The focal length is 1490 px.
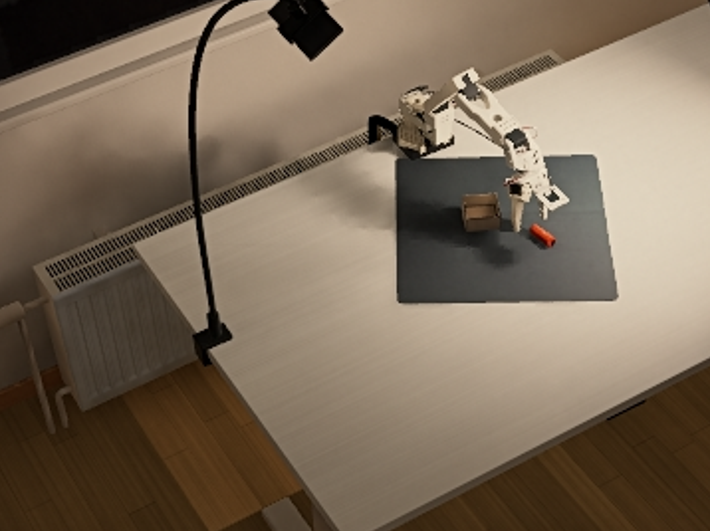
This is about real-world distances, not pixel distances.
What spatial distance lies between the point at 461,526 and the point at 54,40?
1359mm

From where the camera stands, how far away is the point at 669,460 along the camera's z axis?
11.155 ft

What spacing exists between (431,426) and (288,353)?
29.7 centimetres

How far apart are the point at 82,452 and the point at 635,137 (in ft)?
4.797

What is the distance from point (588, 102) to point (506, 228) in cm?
41.7

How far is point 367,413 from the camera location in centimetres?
251.0

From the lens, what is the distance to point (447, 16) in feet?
11.719

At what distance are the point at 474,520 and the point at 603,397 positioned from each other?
0.866 meters

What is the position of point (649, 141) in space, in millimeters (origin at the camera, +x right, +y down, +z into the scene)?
(583, -245, 2978)

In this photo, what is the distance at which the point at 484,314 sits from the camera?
2.663 meters

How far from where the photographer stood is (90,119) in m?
3.179

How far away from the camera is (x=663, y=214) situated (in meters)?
2.829

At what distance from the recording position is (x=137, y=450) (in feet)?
11.362

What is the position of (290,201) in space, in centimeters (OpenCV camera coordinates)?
(-12.5, -12.4, 288.8)

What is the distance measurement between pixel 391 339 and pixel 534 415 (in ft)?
0.966

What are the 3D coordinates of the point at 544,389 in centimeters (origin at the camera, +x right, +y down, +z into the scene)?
(32.2, 21.1, 253.5)

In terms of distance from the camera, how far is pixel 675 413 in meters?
3.497

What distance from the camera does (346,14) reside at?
339.2cm
